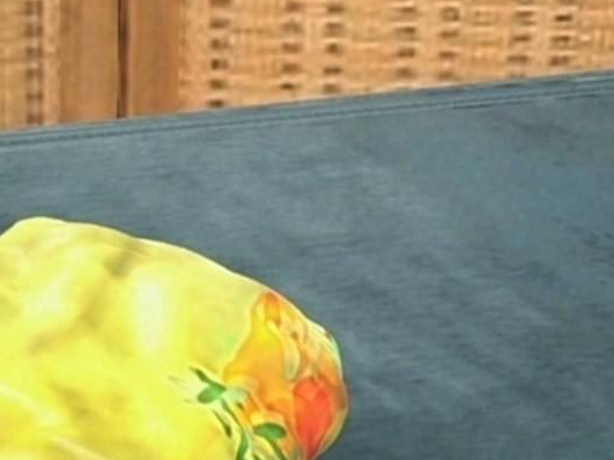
Question: From where this photo was taken, how far away is the surface at (485, 232)? (in mm) Write numbers in words.
Answer: four hundred seventy millimetres

Question: Now find how far the surface at (485, 232) is from the surface at (198, 384). (in mm) Write numbers in words.
Answer: one hundred eighty-six millimetres

Question: the depth at the surface at (198, 384)? (in mm) Write numbers in words.
Answer: two hundred ninety-five millimetres

Question: How much distance separates the camera from the surface at (377, 223)? (in mm) Write numbers in words.
Answer: four hundred seventy-two millimetres

Question: I want to know how far the surface at (527, 194) is from the camera. (in mm) Write numbers in words.
Answer: four hundred ninety-five millimetres

Question: Less than 340 millimetres between the lens and the surface at (229, 141)? Return a boolean.
Answer: false

Question: What depth does the camera see the surface at (394, 318) at? (in mm) Write numbers in words.
Answer: four hundred twenty-two millimetres

